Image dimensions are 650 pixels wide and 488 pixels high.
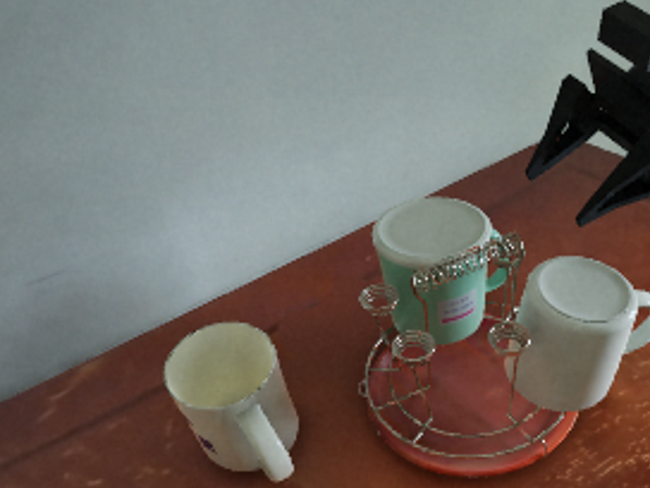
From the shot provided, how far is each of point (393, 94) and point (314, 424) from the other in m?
0.386

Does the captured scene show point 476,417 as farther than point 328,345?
No

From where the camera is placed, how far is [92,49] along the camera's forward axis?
464 mm

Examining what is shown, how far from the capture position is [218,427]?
1.335ft

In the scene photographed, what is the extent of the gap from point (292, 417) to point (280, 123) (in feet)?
0.987

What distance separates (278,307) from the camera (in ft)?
2.019

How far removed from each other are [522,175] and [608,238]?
18.3 cm

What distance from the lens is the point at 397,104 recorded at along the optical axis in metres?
0.665

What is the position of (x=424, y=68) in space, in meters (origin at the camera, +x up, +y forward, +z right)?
(0.213, 0.660, 0.117)

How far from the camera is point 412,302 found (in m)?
0.460

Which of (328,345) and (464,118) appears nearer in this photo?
(328,345)

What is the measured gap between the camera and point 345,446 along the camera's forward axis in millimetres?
458

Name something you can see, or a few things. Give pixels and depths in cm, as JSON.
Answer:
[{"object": "wire mug rack", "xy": [462, 431], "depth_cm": 44.4}, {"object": "plain white mug", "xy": [579, 295], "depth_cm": 37.4}]

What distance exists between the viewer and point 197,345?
46.7 centimetres

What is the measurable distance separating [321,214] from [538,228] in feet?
0.866

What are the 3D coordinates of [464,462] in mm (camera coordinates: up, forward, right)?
(-174, 418, 99)

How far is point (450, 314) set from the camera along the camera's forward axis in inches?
18.10

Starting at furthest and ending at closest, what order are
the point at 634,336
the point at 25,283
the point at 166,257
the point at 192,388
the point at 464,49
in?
the point at 464,49
the point at 166,257
the point at 25,283
the point at 192,388
the point at 634,336
